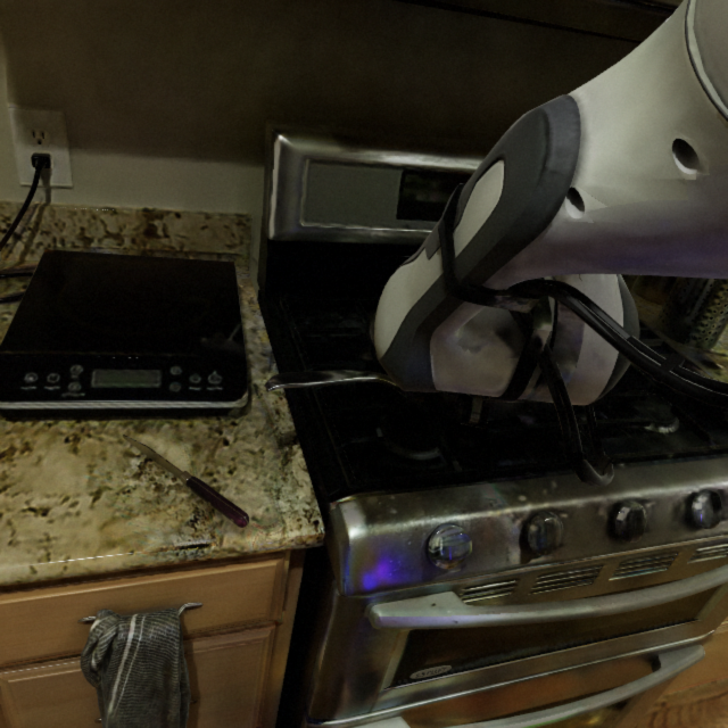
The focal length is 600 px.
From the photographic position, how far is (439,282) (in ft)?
1.075

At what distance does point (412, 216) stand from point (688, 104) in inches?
32.88

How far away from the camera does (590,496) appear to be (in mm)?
738

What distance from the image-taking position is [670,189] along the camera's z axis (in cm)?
20.8

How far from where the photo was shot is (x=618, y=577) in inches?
32.02

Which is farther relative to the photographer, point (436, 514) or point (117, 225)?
point (117, 225)

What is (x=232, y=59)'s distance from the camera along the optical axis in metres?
0.951

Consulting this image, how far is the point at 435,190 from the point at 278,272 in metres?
0.298

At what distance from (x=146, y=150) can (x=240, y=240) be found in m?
0.216

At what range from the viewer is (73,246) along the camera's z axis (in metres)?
1.025

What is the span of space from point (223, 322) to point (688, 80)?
72.5 cm

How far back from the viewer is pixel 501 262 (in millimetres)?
278

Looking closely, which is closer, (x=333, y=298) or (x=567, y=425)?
(x=567, y=425)

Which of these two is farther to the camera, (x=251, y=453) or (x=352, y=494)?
(x=251, y=453)

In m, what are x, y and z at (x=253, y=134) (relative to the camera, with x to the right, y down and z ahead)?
(-0.190, -0.392, 1.025)

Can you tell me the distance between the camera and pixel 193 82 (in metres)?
0.953

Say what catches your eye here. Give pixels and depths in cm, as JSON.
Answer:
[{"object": "stove", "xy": [418, 480], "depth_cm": 69.9}, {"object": "black induction cooktop", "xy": [110, 324], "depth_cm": 79.4}, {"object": "paring knife", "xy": [220, 504], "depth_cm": 63.2}, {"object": "burner knob", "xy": [452, 542], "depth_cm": 65.5}, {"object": "gray dish towel", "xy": [141, 660], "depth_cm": 63.9}]

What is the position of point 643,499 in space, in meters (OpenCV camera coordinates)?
(0.355, 0.173, 0.760)
